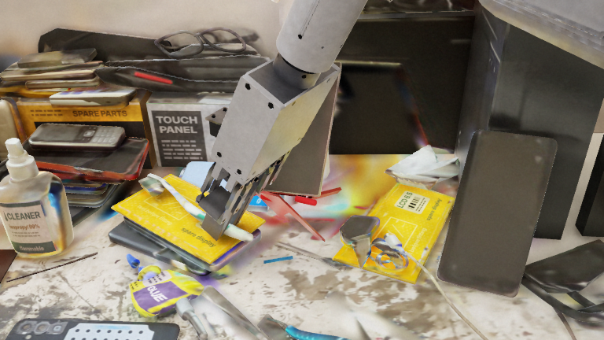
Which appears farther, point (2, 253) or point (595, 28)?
point (2, 253)

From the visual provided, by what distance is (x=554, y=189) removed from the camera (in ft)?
1.87

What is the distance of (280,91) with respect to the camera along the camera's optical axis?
0.40 metres

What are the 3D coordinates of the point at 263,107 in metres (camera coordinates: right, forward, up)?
(-0.029, 0.401, 0.046)

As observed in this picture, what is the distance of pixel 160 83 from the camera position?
0.72 meters

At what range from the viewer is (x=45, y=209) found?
56.1 cm

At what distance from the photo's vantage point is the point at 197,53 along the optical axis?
72.3 centimetres

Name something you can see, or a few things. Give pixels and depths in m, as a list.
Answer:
- cleaner bottle (31, 206): 0.554 m
- black phone (479, 222): 0.540 m
- toothbrush (152, 186): 0.627 m
- keypad phone (91, 139): 0.672 m

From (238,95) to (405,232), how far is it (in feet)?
0.95

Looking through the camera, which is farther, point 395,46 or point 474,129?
point 395,46

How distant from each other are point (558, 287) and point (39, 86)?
2.184 ft

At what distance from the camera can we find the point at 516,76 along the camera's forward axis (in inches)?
20.23

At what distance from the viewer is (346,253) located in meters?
0.58

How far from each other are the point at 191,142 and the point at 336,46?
1.257 ft

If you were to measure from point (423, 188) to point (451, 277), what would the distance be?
0.16m

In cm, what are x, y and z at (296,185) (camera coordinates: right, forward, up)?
(-0.7, 60.6, -1.7)

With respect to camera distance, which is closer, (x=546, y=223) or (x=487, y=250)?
(x=487, y=250)

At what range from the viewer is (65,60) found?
717mm
